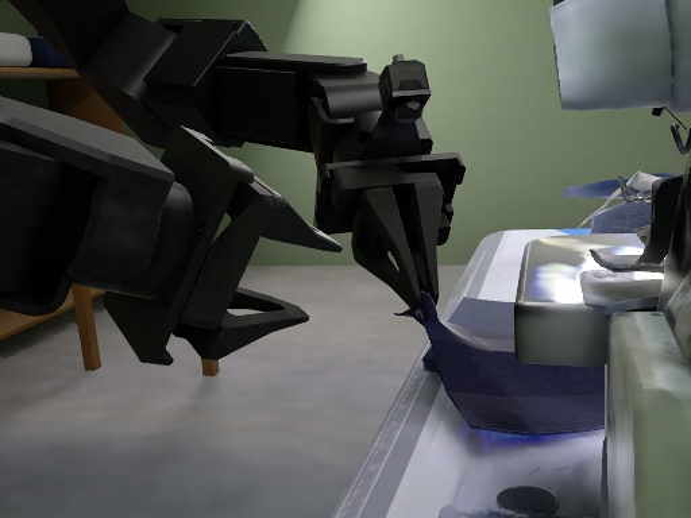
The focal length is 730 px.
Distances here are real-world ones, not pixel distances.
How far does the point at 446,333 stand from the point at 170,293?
7.17 inches

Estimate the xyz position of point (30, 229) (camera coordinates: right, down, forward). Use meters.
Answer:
(-0.123, -0.011, 0.283)

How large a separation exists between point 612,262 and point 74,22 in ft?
1.97

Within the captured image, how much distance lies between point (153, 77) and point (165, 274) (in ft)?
1.41

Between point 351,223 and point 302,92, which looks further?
point 302,92

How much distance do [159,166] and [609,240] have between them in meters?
0.20

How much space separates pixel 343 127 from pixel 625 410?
0.39m

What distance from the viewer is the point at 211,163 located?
0.33 metres

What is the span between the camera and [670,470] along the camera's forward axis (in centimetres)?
14.3

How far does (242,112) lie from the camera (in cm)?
66.0

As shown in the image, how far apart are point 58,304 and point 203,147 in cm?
9.4

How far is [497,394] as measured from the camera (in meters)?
0.41

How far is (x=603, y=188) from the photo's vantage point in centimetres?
72.3

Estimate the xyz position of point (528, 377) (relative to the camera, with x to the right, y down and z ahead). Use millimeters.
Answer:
(108, 70, 429)

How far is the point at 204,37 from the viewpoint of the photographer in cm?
70.0

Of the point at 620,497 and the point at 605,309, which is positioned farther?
the point at 605,309

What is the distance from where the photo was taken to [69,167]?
0.29 m

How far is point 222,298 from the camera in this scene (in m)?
0.34

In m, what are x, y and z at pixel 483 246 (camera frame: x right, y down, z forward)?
(0.169, -0.016, 0.887)

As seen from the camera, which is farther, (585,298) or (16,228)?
(16,228)

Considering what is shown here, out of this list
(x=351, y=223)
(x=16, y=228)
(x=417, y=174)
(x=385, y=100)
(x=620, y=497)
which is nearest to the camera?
(x=620, y=497)

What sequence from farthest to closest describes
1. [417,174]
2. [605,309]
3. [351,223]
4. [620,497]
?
[351,223] → [417,174] → [605,309] → [620,497]

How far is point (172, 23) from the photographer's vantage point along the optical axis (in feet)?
2.44
